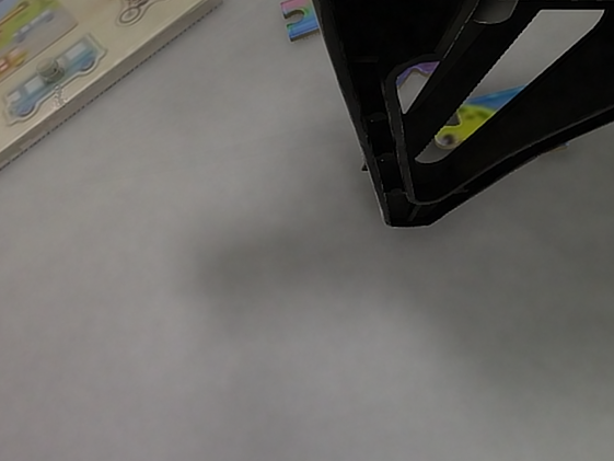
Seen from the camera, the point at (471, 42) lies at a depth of 90 mm.
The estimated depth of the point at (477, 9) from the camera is 42 mm.
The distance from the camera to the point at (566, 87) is 66 mm.
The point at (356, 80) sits 67 mm from the camera.
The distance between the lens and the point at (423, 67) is 158 mm.
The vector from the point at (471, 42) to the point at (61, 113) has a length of 204 mm.
